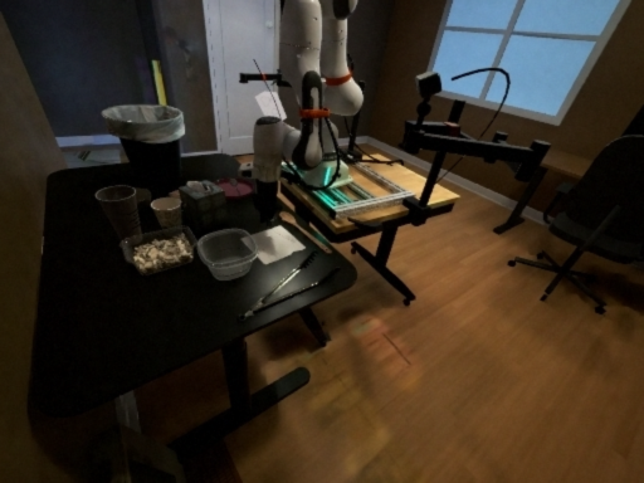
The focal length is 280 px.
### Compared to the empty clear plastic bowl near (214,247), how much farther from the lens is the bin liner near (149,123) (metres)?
~0.184 meters

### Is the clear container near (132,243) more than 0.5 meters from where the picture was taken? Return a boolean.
true

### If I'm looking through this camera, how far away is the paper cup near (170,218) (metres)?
~0.903 meters

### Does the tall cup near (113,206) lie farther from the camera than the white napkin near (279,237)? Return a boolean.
false

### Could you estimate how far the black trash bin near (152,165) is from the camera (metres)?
~1.164 meters

